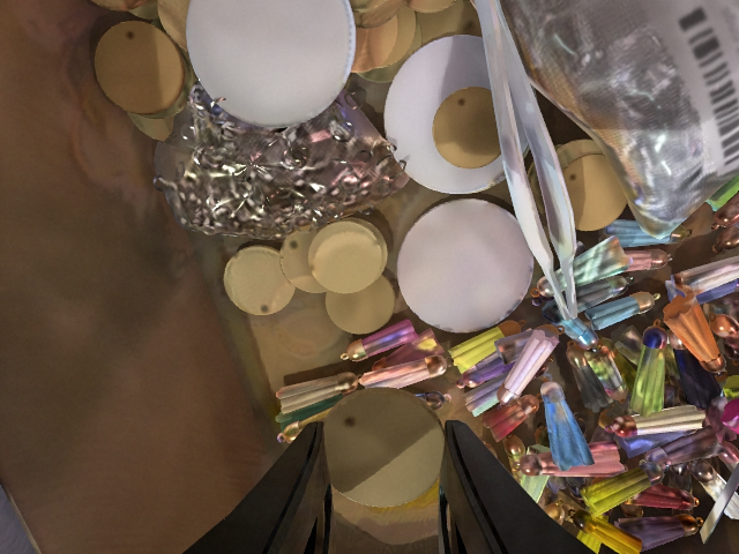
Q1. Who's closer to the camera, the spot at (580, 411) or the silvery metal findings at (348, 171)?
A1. silvery metal findings at (348, 171)

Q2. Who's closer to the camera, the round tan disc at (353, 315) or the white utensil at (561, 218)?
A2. white utensil

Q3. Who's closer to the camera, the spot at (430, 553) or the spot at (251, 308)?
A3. spot at (251, 308)

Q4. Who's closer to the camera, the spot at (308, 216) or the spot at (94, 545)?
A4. spot at (94, 545)

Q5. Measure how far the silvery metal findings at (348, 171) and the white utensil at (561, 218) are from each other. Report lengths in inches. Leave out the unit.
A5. 2.8

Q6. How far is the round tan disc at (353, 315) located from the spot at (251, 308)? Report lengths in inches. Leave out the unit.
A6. 1.5

